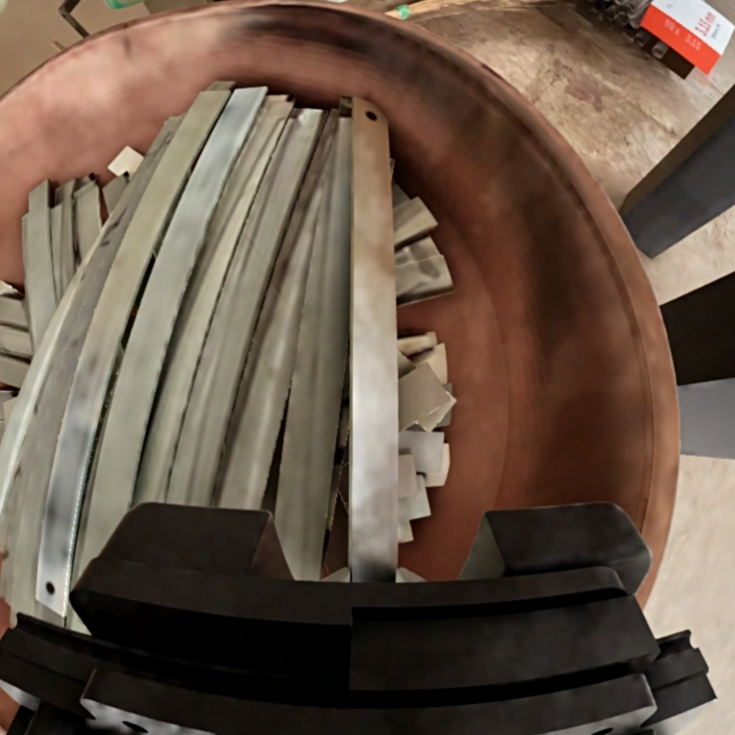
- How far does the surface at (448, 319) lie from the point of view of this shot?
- About 213 mm.
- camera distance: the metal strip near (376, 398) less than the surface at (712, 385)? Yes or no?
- Yes
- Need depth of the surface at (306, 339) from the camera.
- Estimated at 172 mm.
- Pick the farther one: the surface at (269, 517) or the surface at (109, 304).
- It's the surface at (109, 304).
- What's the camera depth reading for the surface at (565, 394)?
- Its depth is about 156 mm.
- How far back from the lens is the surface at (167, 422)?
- I'd say 161 mm.
